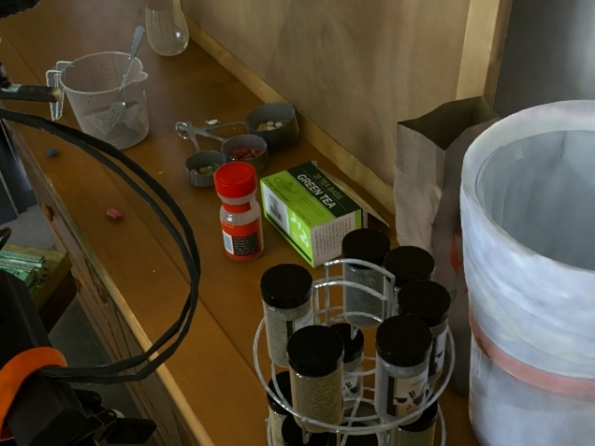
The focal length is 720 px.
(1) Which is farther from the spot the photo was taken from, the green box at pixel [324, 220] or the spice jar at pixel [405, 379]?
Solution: The green box.
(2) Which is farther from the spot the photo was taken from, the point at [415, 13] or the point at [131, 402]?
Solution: The point at [131, 402].
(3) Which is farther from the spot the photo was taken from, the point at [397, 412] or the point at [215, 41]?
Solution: The point at [215, 41].
